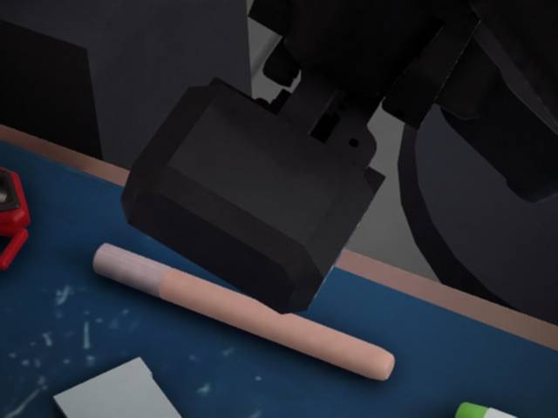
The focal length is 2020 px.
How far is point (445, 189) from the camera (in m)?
1.167
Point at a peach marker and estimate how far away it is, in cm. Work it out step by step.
Location: (369, 358)
Endpoints: (161, 280), (392, 369)
Apparent size = sqrt((392 - 161)^2 + (369 - 280)^2) = 248 px
True size: about 9.4 cm
Depth = focal length * true size / apparent size = 2020 * 9.4 / 248 = 76.6 cm
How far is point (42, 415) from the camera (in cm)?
72.7
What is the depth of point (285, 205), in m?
0.552
